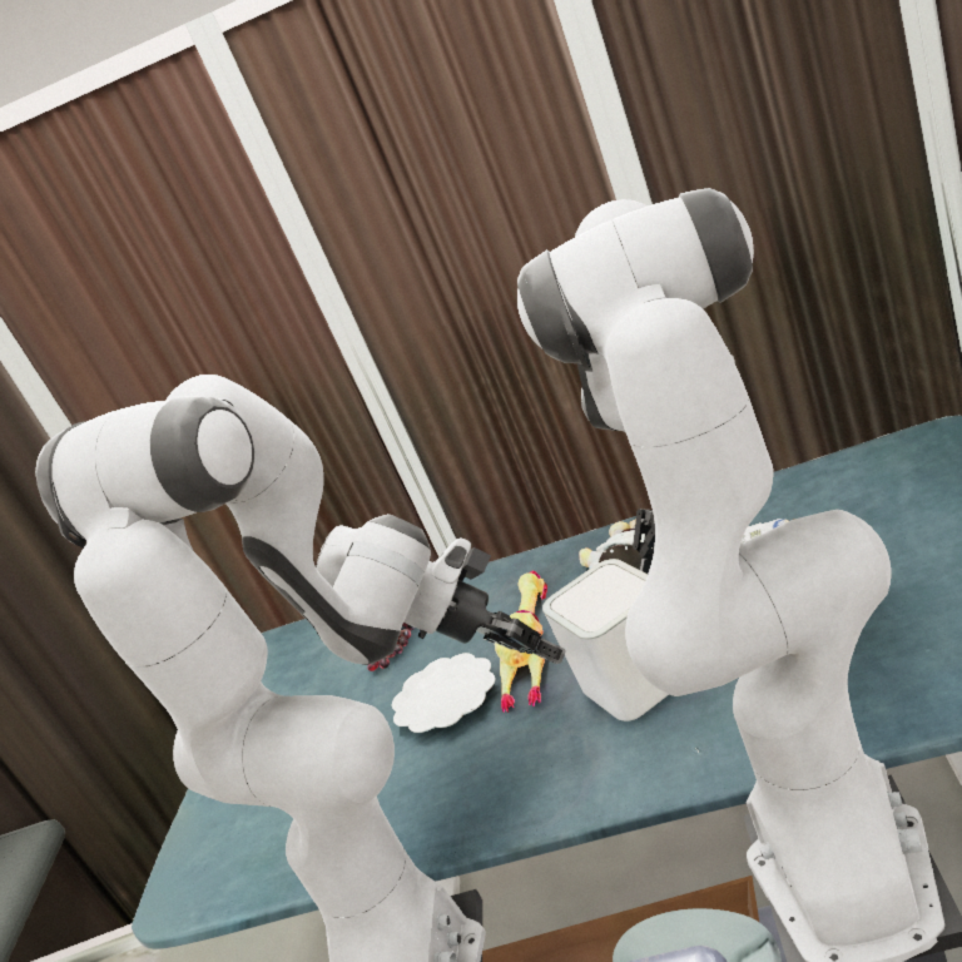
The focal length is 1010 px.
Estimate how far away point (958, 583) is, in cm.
137.1
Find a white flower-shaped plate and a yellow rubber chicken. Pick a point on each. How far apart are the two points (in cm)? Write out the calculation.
White flower-shaped plate: at (452, 692), depth ≈ 158.7 cm
Yellow rubber chicken: at (510, 656), depth ≈ 153.6 cm
Offset in the image plane ≈ 11.0 cm
Depth offset = 158.7 − 153.6 = 5.1 cm
Distance = √(offset in the image plane² + depth offset²) = √(11.0² + 5.1²) = 12.1 cm
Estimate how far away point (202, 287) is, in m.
1.771
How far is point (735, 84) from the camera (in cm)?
160.1
